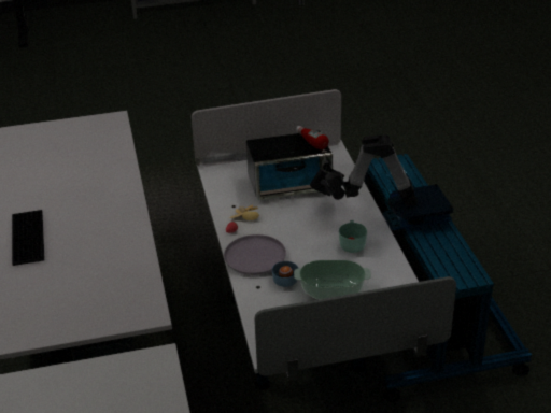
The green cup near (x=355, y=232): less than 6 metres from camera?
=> yes
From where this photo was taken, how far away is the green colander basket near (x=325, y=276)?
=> approximately 3.88 metres
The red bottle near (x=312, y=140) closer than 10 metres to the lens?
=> yes
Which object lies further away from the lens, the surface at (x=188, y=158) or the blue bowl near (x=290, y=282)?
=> the surface at (x=188, y=158)
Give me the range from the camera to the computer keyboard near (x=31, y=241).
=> approximately 3.90 metres
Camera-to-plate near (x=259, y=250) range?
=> approximately 4.07 metres
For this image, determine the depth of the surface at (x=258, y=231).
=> approximately 4.19 metres
